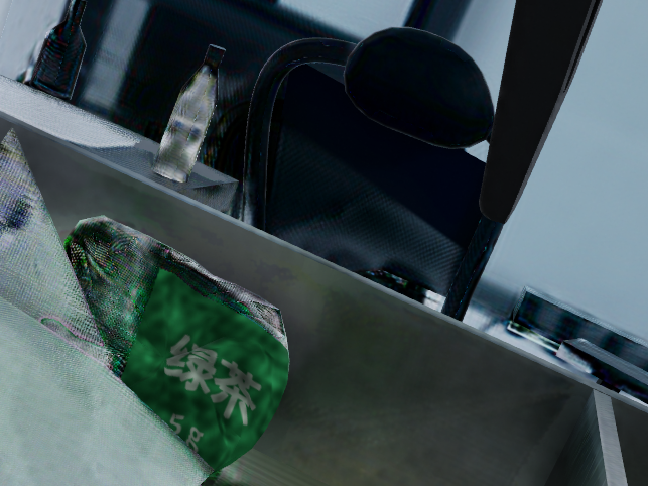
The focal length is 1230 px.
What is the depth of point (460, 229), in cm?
206.5
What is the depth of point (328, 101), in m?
2.061
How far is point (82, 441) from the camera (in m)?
0.363
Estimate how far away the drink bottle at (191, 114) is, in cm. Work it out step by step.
Physical span ≈ 21.7 cm
Edges: (168, 178), (217, 46)
Span in the image = √((217 − 168)² + (178 − 46)²) = 141 px
Depth = focal length × physical span ÷ span in the image = 1230 × 21.7 ÷ 141 = 189.3 cm
